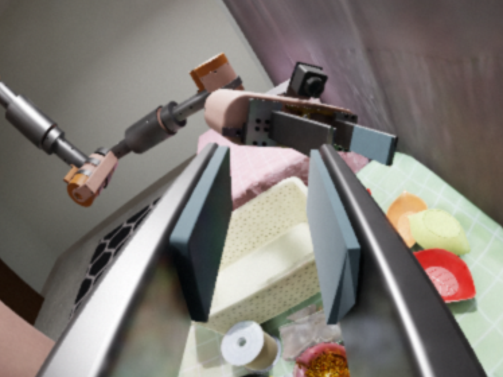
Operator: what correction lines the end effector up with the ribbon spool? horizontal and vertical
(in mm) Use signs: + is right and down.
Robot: -20, +306
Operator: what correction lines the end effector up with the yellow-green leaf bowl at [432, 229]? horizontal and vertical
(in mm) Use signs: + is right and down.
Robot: +227, +169
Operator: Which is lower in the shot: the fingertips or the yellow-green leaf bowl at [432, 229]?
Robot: the yellow-green leaf bowl at [432, 229]
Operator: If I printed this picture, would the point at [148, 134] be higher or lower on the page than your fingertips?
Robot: higher
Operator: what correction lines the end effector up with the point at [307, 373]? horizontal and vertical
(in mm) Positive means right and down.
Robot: +50, +308
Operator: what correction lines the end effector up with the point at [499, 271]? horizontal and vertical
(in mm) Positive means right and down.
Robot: +308, +185
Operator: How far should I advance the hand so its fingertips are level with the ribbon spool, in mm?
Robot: 100
